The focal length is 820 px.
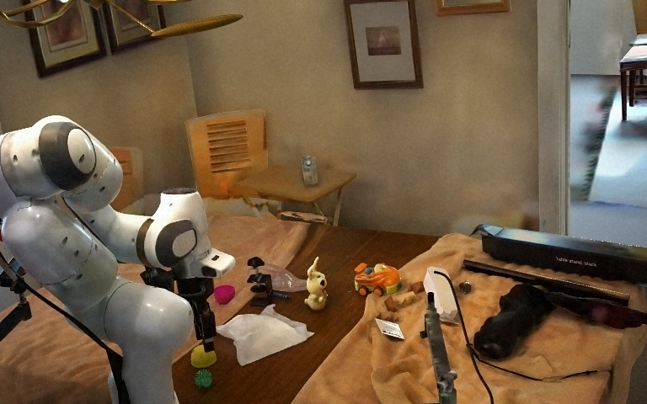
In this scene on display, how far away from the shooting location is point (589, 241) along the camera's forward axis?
2.129 m

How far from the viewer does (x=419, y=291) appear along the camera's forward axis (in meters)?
2.119

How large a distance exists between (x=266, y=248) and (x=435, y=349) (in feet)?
4.246

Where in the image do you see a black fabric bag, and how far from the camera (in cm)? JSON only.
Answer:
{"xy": [505, 334], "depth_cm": 179.9}

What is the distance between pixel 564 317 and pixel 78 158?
47.92 inches

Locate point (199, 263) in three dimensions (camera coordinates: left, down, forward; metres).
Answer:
(0.248, 0.122, 1.645)

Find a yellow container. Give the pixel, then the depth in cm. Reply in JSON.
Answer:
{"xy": [211, 358], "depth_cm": 189.0}

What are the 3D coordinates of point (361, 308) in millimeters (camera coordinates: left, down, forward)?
(-97, 270, 2085)

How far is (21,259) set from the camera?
121.7cm

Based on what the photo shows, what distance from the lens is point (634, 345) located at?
2014 mm

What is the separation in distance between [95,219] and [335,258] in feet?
3.216

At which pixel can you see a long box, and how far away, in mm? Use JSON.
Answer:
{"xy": [550, 249], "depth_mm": 2146}

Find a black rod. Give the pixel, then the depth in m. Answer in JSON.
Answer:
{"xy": [471, 265], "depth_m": 2.203}

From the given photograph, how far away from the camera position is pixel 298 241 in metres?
2.517

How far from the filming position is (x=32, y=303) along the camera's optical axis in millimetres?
2288

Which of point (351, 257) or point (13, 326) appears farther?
point (351, 257)

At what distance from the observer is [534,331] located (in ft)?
6.186

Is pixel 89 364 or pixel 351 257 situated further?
pixel 351 257

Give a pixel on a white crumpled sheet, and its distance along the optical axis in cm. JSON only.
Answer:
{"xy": [265, 337], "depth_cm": 196.9}

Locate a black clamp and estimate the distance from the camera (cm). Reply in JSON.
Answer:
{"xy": [262, 300], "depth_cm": 217.1}

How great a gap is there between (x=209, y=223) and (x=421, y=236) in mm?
725

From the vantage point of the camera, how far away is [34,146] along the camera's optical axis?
118.9 centimetres

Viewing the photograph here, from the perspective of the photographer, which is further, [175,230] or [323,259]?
[323,259]
